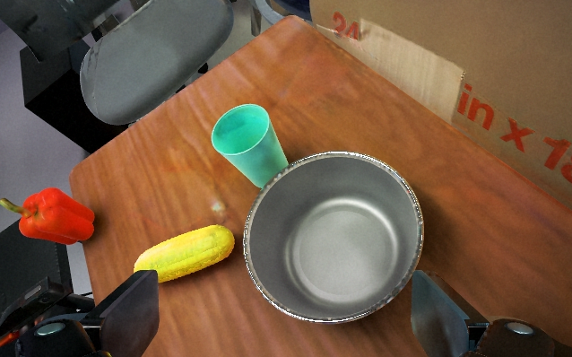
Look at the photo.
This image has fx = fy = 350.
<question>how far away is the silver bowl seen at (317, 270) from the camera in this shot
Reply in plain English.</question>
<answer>The distance from the camera to the silver bowl seen at (317, 270) comes out to 0.268 metres.</answer>
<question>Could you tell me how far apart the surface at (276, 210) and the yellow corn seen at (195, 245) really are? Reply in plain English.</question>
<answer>distance from the surface at (276, 210) to the yellow corn seen at (195, 245) is roughly 0.070 metres</answer>
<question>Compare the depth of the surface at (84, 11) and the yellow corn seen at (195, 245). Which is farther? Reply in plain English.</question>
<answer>From the camera's viewpoint, the farther of the surface at (84, 11) and the yellow corn seen at (195, 245) is the surface at (84, 11).</answer>
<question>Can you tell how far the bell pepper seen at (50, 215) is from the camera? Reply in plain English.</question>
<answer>The range from the camera to the bell pepper seen at (50, 215) is 0.322 metres.</answer>
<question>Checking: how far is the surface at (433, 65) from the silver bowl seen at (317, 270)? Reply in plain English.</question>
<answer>The distance of the surface at (433, 65) from the silver bowl seen at (317, 270) is about 0.205 metres.</answer>
